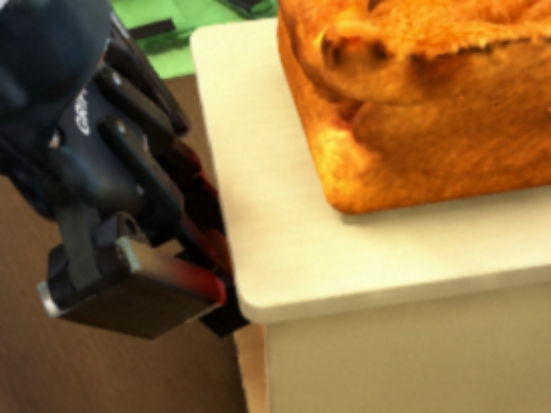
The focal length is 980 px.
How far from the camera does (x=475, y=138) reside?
29.2cm

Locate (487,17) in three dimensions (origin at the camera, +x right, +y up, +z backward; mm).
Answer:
(61, 55, -288)

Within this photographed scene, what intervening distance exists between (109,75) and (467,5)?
0.12 meters

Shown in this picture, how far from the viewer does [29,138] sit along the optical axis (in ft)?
0.91

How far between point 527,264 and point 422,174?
0.04m

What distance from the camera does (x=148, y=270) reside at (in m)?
0.28

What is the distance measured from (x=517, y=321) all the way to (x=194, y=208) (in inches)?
5.14

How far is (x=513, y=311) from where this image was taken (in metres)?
0.32

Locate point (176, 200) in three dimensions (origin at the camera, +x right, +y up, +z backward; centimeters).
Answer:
(-3.3, 0.2, -32.3)

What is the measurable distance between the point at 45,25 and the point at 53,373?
18.7 cm

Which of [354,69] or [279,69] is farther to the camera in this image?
[279,69]

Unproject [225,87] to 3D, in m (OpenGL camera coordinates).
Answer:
(-0.019, 0.044, -0.365)

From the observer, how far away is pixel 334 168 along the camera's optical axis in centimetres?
29.7

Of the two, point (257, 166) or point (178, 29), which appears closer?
point (257, 166)

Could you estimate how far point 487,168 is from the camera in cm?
30.1

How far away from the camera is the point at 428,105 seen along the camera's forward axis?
278mm

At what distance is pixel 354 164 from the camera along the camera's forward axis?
0.29 meters

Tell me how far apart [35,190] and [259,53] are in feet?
0.41

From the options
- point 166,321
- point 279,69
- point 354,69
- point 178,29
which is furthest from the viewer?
point 178,29

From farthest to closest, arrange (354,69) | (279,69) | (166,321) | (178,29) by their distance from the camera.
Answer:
(178,29)
(279,69)
(166,321)
(354,69)

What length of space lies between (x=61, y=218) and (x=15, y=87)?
4.4 centimetres

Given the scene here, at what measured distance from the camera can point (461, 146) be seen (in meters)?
0.29

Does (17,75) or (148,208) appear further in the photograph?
(148,208)
